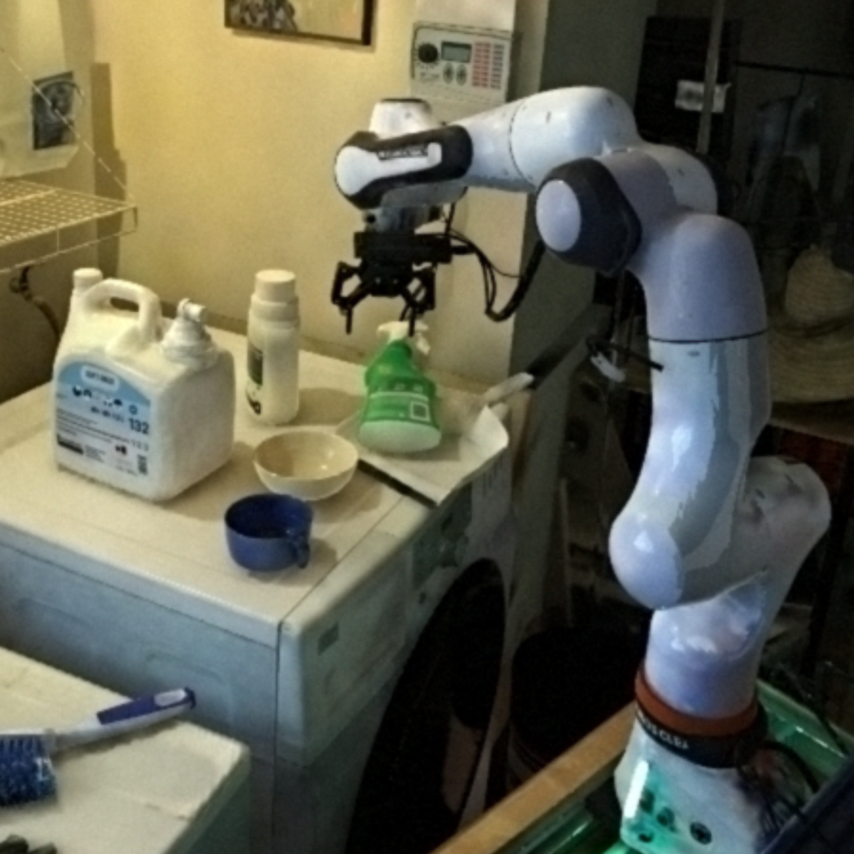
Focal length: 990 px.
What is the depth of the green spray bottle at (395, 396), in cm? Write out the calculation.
Actual span ≈ 10.5 cm
Edge pixels: (367, 396), (435, 396)
Span in pixels = 435 − 367 = 68 px
Distance from the camera = focal length × actual span / span in pixels = 990 × 10.5 / 68 = 152.9 cm
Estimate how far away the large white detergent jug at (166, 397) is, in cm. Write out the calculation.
Actual span ≈ 24.7 cm
Edge pixels: (53, 368), (235, 415)
Span in pixels = √((235 − 53)² + (415 − 368)²) = 188 px
Distance from the camera = focal length × actual span / span in pixels = 990 × 24.7 / 188 = 130.1 cm
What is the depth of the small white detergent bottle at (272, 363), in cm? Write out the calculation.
Actual span ≈ 19.2 cm
Edge pixels: (271, 423), (274, 302)
Span in pixels = √((274 − 271)² + (423 − 302)²) = 121 px
Distance from the camera = focal length × actual span / span in pixels = 990 × 19.2 / 121 = 157.1 cm
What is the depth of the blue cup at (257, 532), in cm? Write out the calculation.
Actual span ≈ 10.2 cm
Edge pixels: (224, 532), (311, 532)
Span in pixels = 311 − 224 = 87 px
Distance from the camera = focal length × actual span / span in pixels = 990 × 10.2 / 87 = 116.1 cm
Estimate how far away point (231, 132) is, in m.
1.90
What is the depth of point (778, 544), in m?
0.93
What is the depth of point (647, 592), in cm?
88.9
